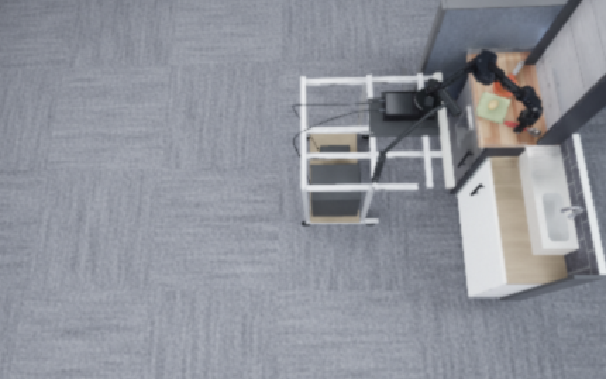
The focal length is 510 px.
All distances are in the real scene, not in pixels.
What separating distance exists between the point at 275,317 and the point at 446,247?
0.838 m

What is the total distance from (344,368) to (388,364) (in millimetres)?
187

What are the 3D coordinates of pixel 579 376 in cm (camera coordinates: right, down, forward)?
(114.3, 77.4, 216.3)

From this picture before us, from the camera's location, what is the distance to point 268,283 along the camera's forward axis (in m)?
2.323

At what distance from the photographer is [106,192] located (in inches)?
97.92

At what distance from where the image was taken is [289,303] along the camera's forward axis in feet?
7.522

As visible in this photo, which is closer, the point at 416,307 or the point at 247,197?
the point at 416,307

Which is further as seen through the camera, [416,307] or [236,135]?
[236,135]

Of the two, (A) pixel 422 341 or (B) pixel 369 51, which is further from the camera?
(B) pixel 369 51

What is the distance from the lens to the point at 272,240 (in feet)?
7.820

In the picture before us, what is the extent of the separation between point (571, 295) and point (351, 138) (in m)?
1.182

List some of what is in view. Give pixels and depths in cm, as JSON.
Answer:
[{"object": "green towel", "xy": [502, 110], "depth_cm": 187.1}, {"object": "white cupboard", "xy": [477, 244], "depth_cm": 210.5}]

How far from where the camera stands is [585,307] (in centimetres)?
224.5

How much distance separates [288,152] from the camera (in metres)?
2.515

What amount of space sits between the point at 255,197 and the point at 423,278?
86.1cm

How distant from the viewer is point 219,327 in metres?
2.272

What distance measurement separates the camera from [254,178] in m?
2.481

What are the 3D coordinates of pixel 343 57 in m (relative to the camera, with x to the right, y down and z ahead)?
(0.211, -0.703, 2.669)
